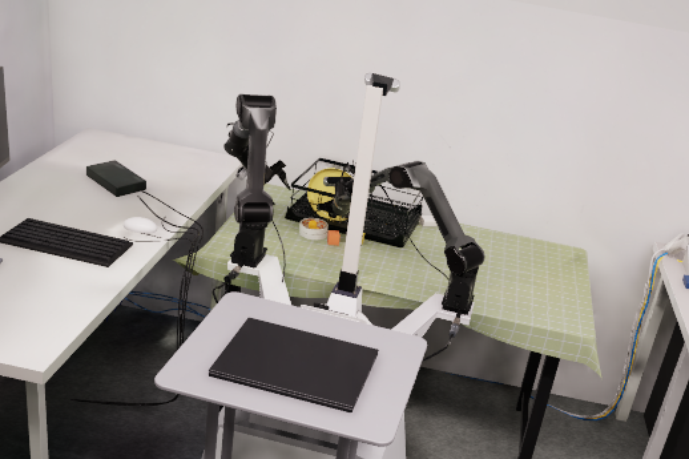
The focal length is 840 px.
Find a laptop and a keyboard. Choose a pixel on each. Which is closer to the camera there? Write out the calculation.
Laptop: pixel (286, 366), depth ≈ 183.2 cm
Keyboard: pixel (79, 245), depth ≈ 228.6 cm
Depths: 183.2 < 228.6
Closer: laptop
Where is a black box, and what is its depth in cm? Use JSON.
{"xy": [103, 172], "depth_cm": 268.5}
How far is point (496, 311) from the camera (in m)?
2.47
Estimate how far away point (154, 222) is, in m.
2.50
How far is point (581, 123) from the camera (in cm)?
282.7
